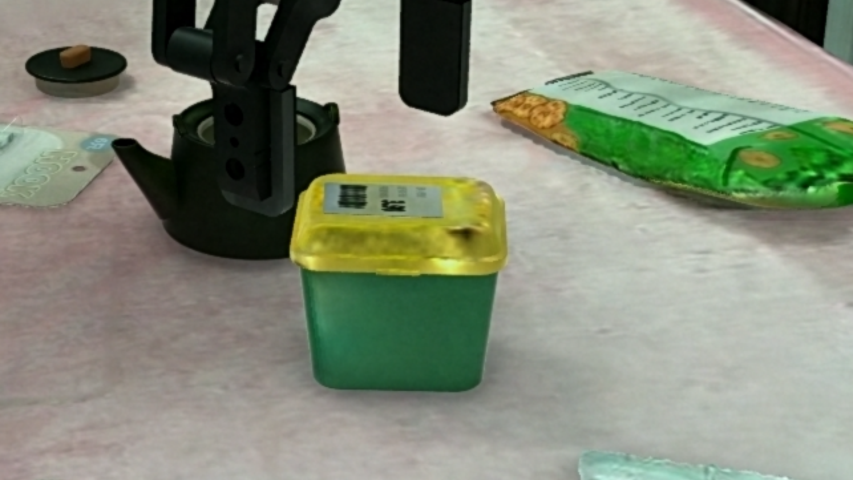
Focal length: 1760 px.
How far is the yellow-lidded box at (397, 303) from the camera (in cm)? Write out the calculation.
True size ~ 9.2 cm
Edges: (395, 390), (400, 175)
Size in the image = sqrt((400 - 395)**2 + (390 - 175)**2) = 215 px
Depth = focal length * true size / size in the image = 1760 * 9.2 / 215 = 75.3 cm
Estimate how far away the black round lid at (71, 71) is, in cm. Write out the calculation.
True size ~ 5.4 cm
Edges: (28, 71), (121, 71)
Size in the image = 121 - 28 = 93 px
Depth = focal length * true size / size in the image = 1760 * 5.4 / 93 = 102.2 cm
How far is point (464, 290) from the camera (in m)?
0.72
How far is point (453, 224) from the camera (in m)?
0.72
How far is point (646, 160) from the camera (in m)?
0.95
